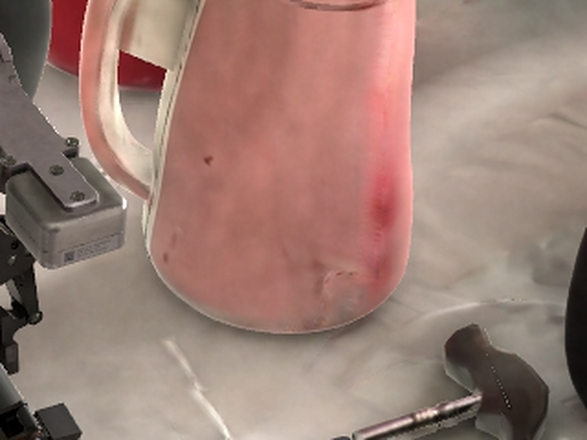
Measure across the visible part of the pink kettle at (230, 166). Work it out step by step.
True span ≈ 18.7 cm
Edge pixels: (101, 166), (410, 166)
Apparent span = 410 - 101 = 309 px
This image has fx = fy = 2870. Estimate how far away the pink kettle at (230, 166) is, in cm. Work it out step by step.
Depth = focal length × true span / apparent span = 2870 × 18.7 / 309 = 173.7 cm
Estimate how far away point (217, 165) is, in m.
1.670
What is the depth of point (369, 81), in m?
1.639
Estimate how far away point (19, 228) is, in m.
1.239
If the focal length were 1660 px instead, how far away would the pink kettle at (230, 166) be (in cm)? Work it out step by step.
Depth = focal length × true span / apparent span = 1660 × 18.7 / 309 = 100.5 cm
